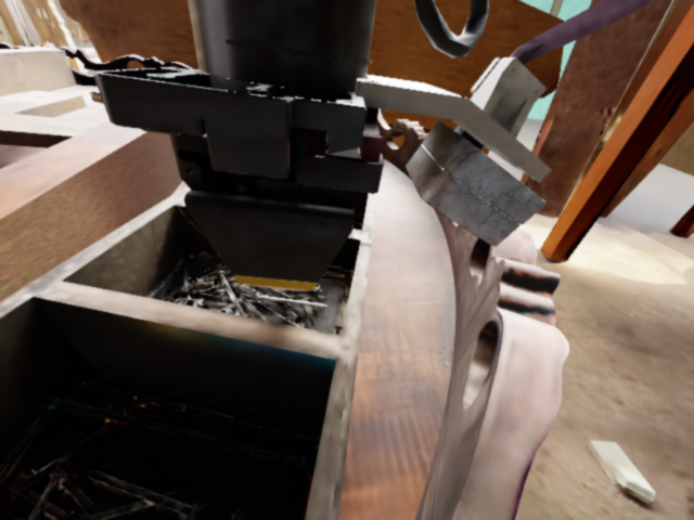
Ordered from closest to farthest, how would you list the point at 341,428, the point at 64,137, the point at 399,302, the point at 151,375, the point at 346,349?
the point at 341,428 → the point at 346,349 → the point at 151,375 → the point at 399,302 → the point at 64,137

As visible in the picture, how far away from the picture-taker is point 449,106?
7.9 cm

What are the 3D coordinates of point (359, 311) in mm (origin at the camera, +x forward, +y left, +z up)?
(134, -6, -25)

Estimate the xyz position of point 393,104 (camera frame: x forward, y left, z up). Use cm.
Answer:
(8.1, -1.4, 4.6)

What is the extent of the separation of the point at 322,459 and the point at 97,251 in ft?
0.502

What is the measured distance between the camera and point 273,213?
9.8cm

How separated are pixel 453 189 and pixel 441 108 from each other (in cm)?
2.5

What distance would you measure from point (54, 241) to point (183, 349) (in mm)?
169

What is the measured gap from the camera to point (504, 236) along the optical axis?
10.5 centimetres

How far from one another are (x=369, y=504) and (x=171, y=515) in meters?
0.097

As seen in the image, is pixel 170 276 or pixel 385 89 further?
pixel 170 276

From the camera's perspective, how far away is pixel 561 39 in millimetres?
100

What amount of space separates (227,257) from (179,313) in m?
0.037

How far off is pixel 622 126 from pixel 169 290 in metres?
1.385

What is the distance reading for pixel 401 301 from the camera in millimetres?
274

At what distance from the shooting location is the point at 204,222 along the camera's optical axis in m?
0.099

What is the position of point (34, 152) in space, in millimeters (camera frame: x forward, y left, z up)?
(436, 498, 172)

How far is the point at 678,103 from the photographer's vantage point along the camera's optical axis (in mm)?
845

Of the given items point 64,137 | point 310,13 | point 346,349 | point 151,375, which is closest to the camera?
point 310,13

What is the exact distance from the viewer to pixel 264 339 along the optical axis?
115mm

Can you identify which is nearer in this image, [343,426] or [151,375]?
[343,426]

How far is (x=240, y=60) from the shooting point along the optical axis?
0.243ft

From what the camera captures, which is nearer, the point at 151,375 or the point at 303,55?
the point at 303,55
